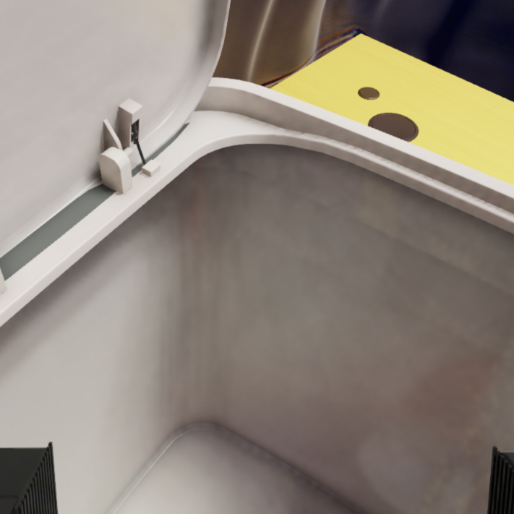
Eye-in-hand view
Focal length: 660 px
**am i left of point (100, 262)
Write 1 for yes and 0 for no.**
0

**how far in front of the tool tip is point (100, 262), along the approach
Report lengths in inches.**
Around 8.1 in forward.

